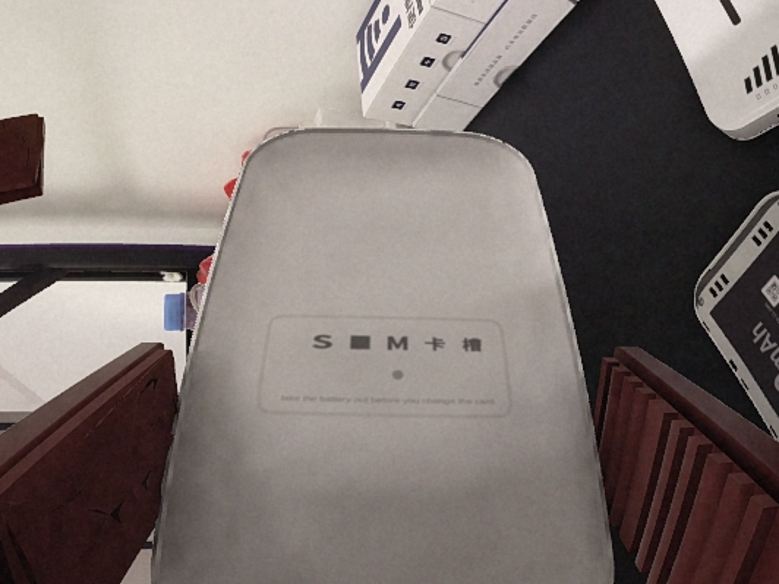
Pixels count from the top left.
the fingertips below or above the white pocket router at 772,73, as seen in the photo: below
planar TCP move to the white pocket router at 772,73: 13.2 cm right / 8.5 cm up
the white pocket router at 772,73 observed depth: 13.3 cm
